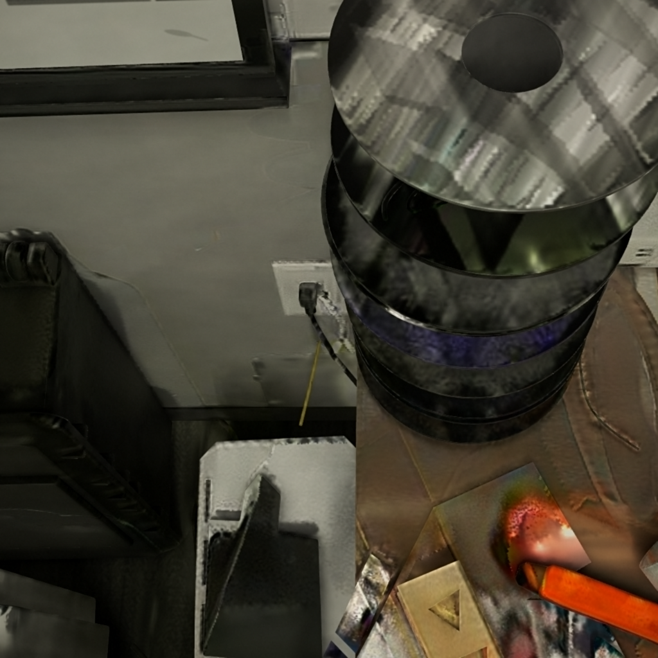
sensor-to-filament spool at (356, 242) distance: 24.4 in
line length the spot at pixel (141, 187) to the tan block at (453, 623): 21.9 in
the tan block at (453, 623) range from camera: 29.2 in
the spot at pixel (130, 395) depth estimate: 55.5 in
the spot at pixel (469, 572) camera depth: 31.3 in
camera range to the spot at pixel (301, 129): 36.1 in
lens-to-spot at pixel (159, 220) distance: 42.3 in
